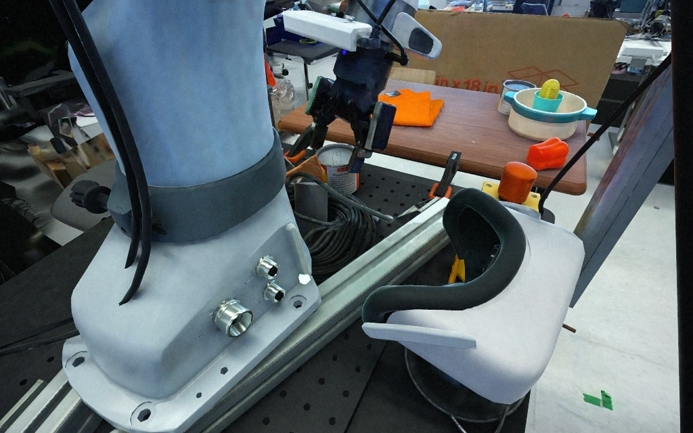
What's the straight distance from the white headset at 510,348 over to the point at 220,102?
1. 2.8 inches 2. 9.1 inches 3. 4.1 inches 4. 6.1 inches
Answer: 2
Distance of the point at 43,281 from the lens?
1. 35.8 inches 2. 17.5 inches
Answer: 2
What is the depth value of the white headset at 510,348?
1. 15.8 inches 2. 8.6 inches
Answer: 2
How far apart, point to point, are the point at 471,42 and the orange-red toy pepper at 543,154?
1. 54.2 inches 2. 16.9 inches 3. 25.0 inches 4. 36.8 inches
Answer: 2
Between the black orange clamp at 452,164 and the point at 660,390, how far is it?
1. 17.3 inches 2. 43.0 inches 3. 67.7 inches 4. 27.3 inches
Answer: 2
Determine the distance from the point at 552,348 to the point at 43,281.
1. 22.1 inches 2. 10.4 inches 3. 7.1 inches 4. 15.2 inches
Answer: 1
